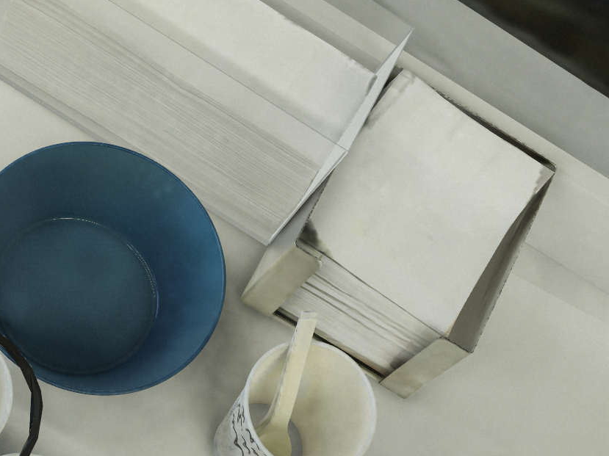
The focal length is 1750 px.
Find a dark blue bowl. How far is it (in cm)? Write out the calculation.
Location: (69, 214)
Endpoints: (0, 171), (191, 361)
Size in the image = √((191 − 0)² + (361 − 171)²) = 269 px
True size ≈ 17.6 cm
Depth = focal length × true size / size in the image = 1750 × 17.6 / 269 = 114.5 cm
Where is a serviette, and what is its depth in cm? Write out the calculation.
Location: (408, 240)
Endpoints: (368, 287), (476, 121)
Size in the image = √((476 − 368)² + (287 − 121)²) = 198 px
True size ≈ 13.8 cm
Depth = focal length × true size / size in the image = 1750 × 13.8 / 198 = 122.0 cm
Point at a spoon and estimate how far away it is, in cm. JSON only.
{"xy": [269, 415], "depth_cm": 113.9}
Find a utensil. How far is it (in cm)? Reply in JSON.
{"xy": [292, 380], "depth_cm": 111.8}
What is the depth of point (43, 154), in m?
1.158
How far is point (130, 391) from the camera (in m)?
1.115
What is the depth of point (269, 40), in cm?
117.7
